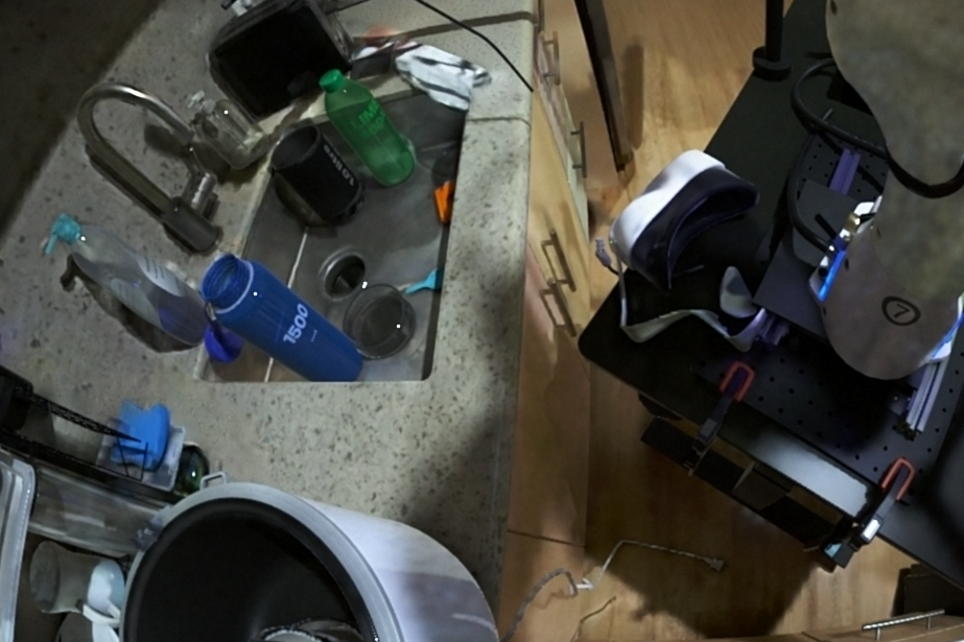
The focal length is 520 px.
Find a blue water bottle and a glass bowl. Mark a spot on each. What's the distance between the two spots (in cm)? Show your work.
Blue water bottle: pixel (258, 323), depth ≈ 59.6 cm
Glass bowl: pixel (379, 310), depth ≈ 82.5 cm
Offset across the image ≈ 11.4 cm
Depth offset = 82.5 − 59.6 = 22.9 cm
Distance = √(offset across the image² + depth offset²) = √(11.4² + 22.9²) = 25.6 cm
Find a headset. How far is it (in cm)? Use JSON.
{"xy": [688, 188], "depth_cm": 56.2}
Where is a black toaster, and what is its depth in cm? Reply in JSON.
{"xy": [309, 32], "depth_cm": 82.9}
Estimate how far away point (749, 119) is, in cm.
66.8
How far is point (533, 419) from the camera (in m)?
0.703
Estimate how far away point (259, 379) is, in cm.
83.1
